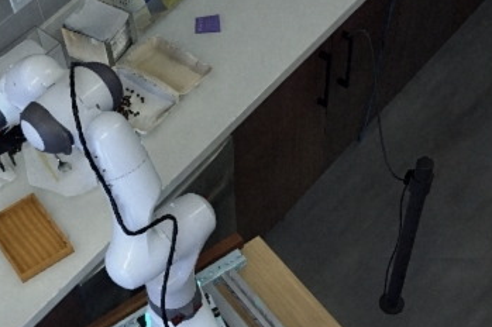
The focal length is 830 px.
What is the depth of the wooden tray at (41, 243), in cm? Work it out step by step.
Actual size ≈ 13.2 cm
Edges: (5, 251), (49, 222)
Size in pixels = √((49 - 5)² + (251 - 222)²) = 53 px
Distance = focal length · actual size / size in pixels = 830 · 13.2 / 53 = 206.7 cm
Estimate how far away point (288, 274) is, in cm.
207.2
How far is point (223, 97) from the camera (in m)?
2.279
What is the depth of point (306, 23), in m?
2.392
